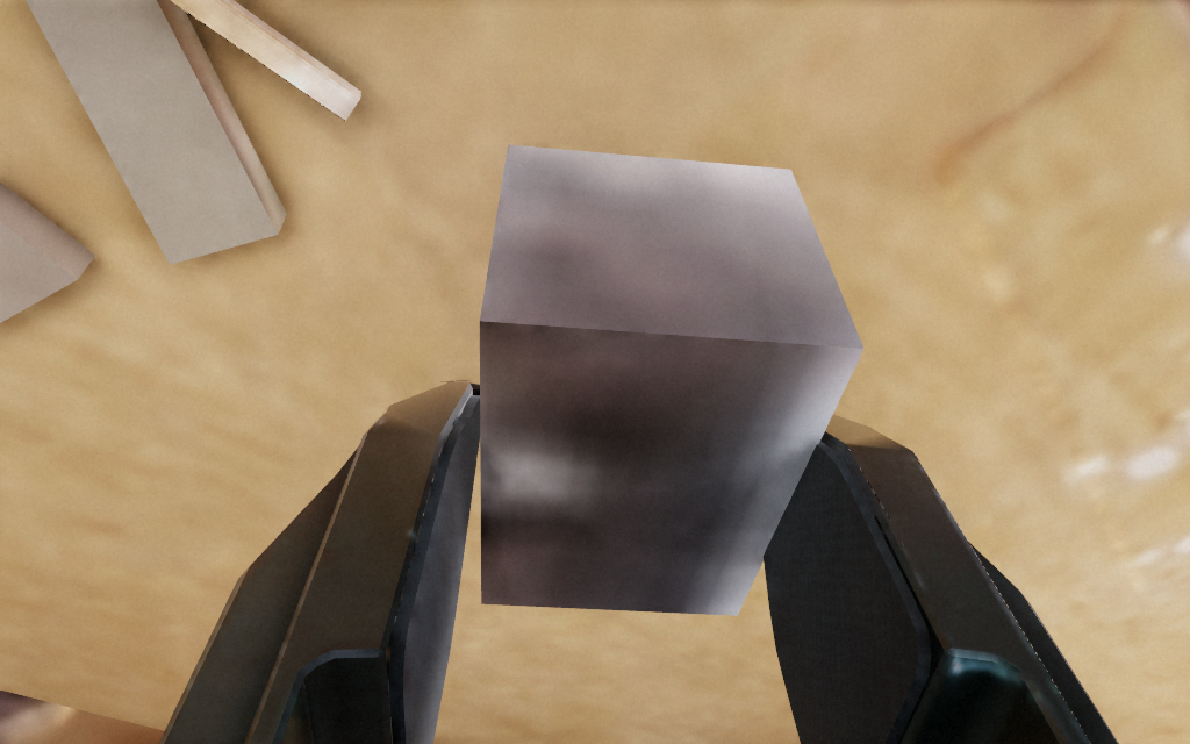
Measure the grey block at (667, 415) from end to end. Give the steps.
Physical size: about 5.8 cm
Edge pixels: (658, 612), (679, 159)
Size in pixels = sqrt((679 - 658)^2 + (612 - 159)^2) = 453 px
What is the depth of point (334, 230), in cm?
16.9
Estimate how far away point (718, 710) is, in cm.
32.9
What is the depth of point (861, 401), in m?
0.215
